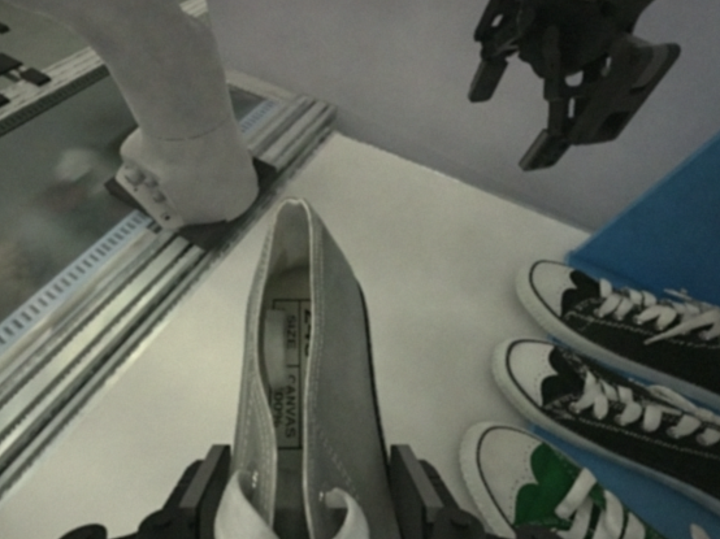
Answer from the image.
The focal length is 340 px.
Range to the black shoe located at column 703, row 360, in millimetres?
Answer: It's roughly 407 mm from the lens.
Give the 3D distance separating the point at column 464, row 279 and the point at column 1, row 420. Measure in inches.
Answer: Roughly 22.0 in in a straight line.
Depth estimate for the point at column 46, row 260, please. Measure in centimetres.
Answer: That's 39.5 cm.
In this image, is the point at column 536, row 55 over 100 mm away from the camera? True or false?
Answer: true
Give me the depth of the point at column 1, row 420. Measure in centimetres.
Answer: I'd say 31.8 cm.
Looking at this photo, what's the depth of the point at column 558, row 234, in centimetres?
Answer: 54.5 cm or so.
